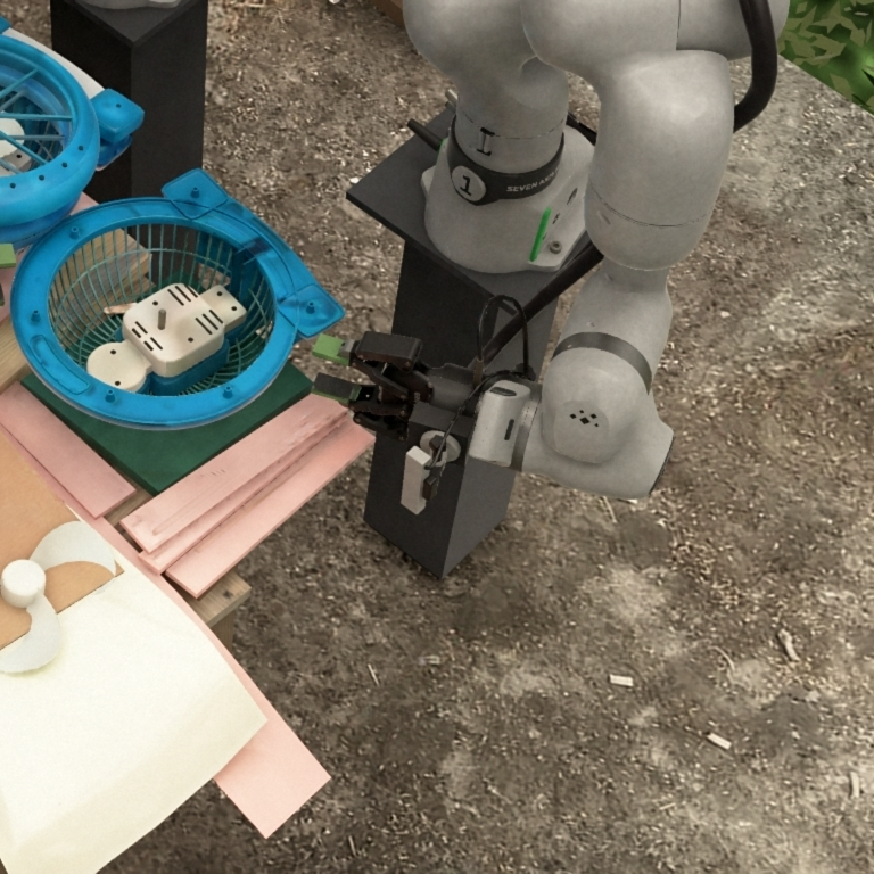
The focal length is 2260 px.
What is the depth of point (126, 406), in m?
2.19
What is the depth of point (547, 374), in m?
2.09
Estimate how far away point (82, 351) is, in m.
2.34
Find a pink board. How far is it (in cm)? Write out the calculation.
Pixel: (54, 438)
Edge pixels: (27, 450), (59, 418)
Size in the image = √((59 - 27)² + (450 - 418)²) = 45 px
True size ≈ 4.8 cm
Distance from the camera = focal length × true size / size in the image = 2260 × 4.8 / 45 = 241.1 cm
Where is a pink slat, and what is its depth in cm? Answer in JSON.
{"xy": [194, 530], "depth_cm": 226.0}
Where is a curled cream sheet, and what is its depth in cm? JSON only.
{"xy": [153, 703], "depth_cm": 213.3}
